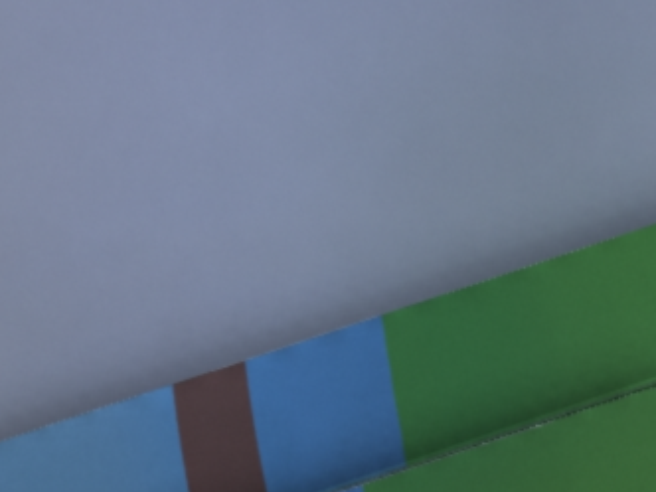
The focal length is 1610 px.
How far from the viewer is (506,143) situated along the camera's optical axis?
132 millimetres

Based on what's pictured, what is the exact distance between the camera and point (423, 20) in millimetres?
135

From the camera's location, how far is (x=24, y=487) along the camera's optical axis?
125mm

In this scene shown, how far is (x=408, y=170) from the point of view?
5.23 inches

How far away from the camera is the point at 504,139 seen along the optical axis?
13.3 centimetres

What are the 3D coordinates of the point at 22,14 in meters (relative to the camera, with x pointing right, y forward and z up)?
(-0.026, 0.139, 0.020)

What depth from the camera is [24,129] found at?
13.7 cm

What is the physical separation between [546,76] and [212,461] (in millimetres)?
42

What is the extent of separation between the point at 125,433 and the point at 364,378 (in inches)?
0.74

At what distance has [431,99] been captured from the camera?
5.27 inches

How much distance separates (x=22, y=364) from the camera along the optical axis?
0.435 ft

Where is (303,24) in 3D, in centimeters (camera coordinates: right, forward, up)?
(-0.2, 13.6, 1.9)

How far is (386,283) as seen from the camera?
5.16 inches

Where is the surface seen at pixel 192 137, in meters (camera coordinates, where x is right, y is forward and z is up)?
(-0.011, 0.135, 0.009)

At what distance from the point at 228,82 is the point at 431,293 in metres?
0.025

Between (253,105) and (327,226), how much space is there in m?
0.012
